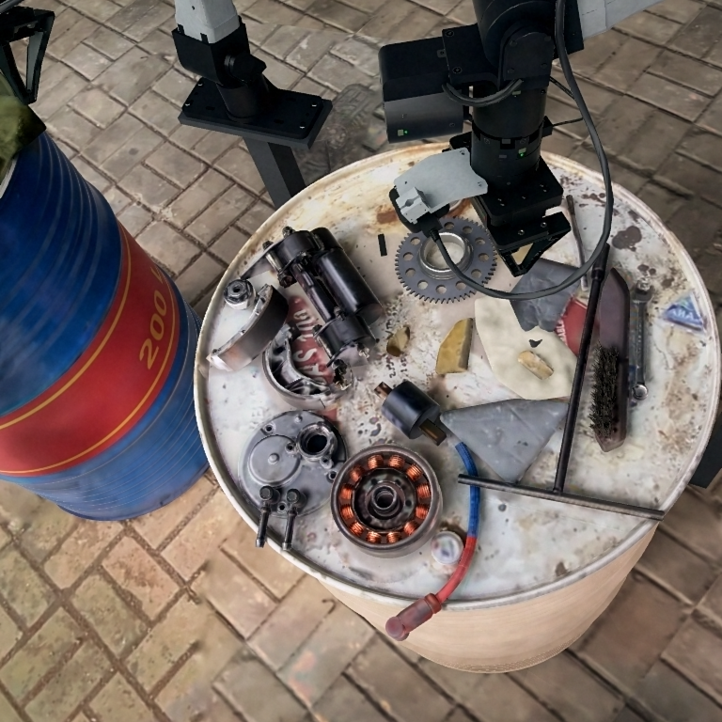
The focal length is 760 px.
Prompt: What's the distance to the copper stator coil seen at column 373, row 510 from the camera position? Answer in a sentence.
Response: The camera is 0.753 meters from the copper stator coil seen at column 373, row 510.

Prompt: What's the distance to the white rag seen at column 501, row 320 from the camera position? Answer in a sentence.
Response: The camera is 0.834 meters from the white rag seen at column 501, row 320.

Prompt: What's the distance to the point at column 177, row 215 from the camera position? Answer in a sentence.
Response: The camera is 2.195 meters from the point at column 177, row 215.

Prompt: What's the distance to the toothed metal gear seen at column 434, row 282 from the camera position? Answer in a sentence.
Response: The camera is 0.869 meters from the toothed metal gear seen at column 434, row 282.

Prompt: What's the distance to the black starter motor seen at column 285, row 254 from the camera position? Answer in a sentence.
Response: The camera is 0.871 meters from the black starter motor seen at column 285, row 254.

Prompt: What's the distance to the grey triangular slab seen at column 529, row 424 from the camera position? Answer in a sentence.
Response: The camera is 0.772 meters from the grey triangular slab seen at column 529, row 424.

Prompt: i need the depth for the point at column 310, row 387
Tell me briefly.
Response: 0.828 meters, roughly.

